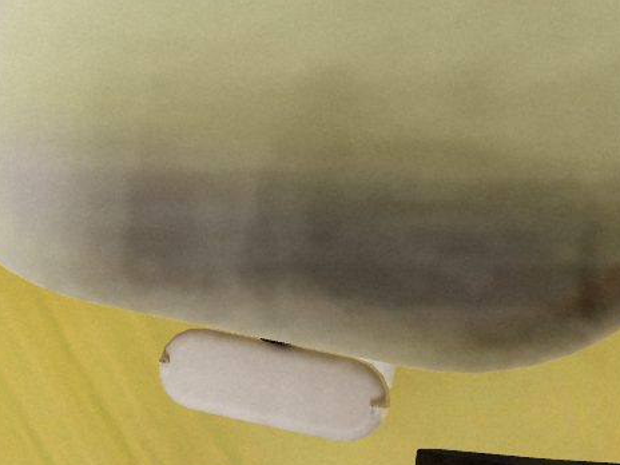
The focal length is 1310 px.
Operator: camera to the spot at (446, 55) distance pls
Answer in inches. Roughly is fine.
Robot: About 7 in.
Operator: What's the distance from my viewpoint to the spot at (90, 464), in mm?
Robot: About 358 mm.
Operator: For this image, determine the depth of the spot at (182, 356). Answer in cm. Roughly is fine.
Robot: About 22 cm.
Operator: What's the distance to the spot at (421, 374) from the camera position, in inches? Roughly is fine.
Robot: About 14 in.
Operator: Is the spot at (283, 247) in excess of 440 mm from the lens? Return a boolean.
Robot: False
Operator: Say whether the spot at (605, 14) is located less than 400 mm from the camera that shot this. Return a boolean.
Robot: True
